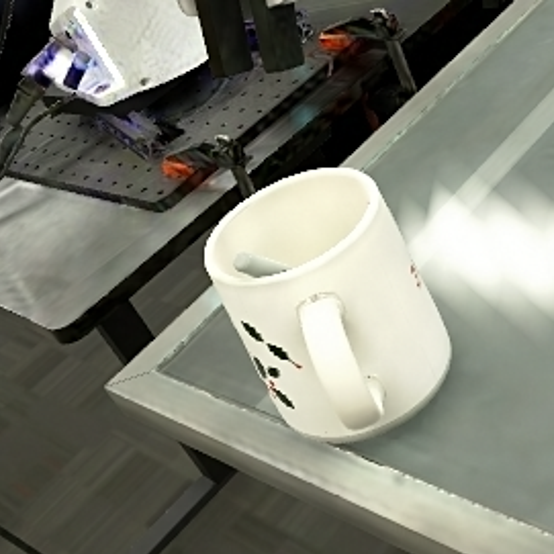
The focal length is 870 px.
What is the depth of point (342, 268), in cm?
37.7
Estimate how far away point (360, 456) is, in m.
0.431
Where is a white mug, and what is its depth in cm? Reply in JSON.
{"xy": [354, 297], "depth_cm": 38.5}
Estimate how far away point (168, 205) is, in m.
0.739
